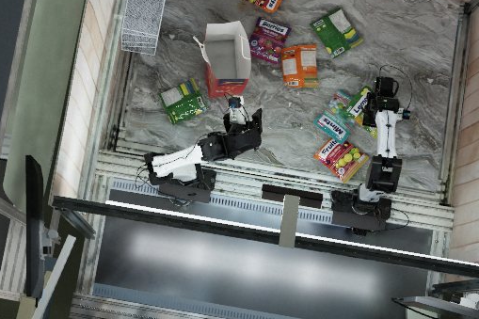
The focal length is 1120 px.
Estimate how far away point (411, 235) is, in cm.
385.5
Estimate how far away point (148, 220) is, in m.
2.959
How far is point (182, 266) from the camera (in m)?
3.879
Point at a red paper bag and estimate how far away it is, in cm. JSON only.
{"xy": [230, 72], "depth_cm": 400.1}
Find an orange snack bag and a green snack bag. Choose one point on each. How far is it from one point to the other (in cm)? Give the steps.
Orange snack bag: at (297, 65), depth: about 396.1 cm
Green snack bag: at (334, 32), depth: about 397.7 cm
Gap across the image: about 17.7 cm
Depth gap = 397.7 - 396.1 = 1.6 cm
Distance = sqrt(gap across the image^2 + depth gap^2) = sqrt(17.7^2 + 1.6^2) = 17.8 cm
